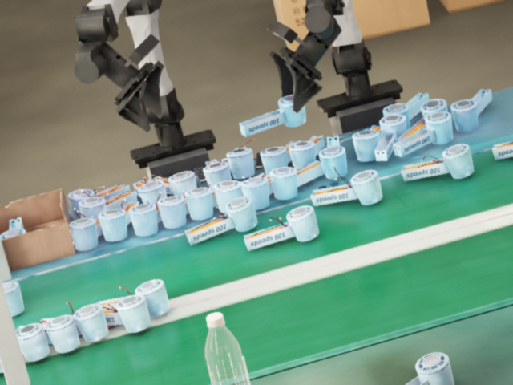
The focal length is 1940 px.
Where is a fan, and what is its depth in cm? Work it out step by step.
Location: (243, 210)
Edges: (185, 233), (254, 210)
Apparent size = sqrt((254 - 185)^2 + (233 - 210)^2) = 73 px
Physical size ≈ 15.5 cm
Distance = focal length * physical size / apparent size = 1940 * 15.5 / 73 = 411.9 cm
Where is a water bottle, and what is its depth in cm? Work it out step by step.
Location: (223, 354)
Edges: (205, 354), (240, 346)
Apparent size = sqrt((240 - 205)^2 + (354 - 346)^2) = 36 px
Physical size ≈ 6.2 cm
Distance = focal length * physical size / apparent size = 1940 * 6.2 / 36 = 334.1 cm
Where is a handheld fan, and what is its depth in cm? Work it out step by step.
Location: (134, 308)
Edges: (122, 299), (131, 332)
Apparent size = sqrt((131 - 122)^2 + (332 - 299)^2) = 34 px
Physical size ≈ 6.9 cm
Distance = focal length * physical size / apparent size = 1940 * 6.9 / 34 = 393.7 cm
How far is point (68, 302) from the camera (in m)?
3.768
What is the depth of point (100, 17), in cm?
416.8
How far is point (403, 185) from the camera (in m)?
4.127
